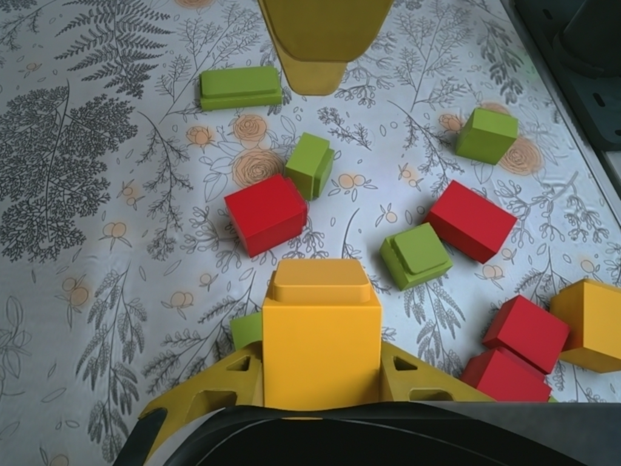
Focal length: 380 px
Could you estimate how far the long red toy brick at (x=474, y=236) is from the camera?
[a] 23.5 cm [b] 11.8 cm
a
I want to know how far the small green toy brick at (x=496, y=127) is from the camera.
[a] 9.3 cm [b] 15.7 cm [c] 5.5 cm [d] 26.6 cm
d
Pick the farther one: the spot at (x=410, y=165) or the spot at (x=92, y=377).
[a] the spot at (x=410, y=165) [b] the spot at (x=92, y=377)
a
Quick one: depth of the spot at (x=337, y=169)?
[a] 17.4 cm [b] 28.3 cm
b
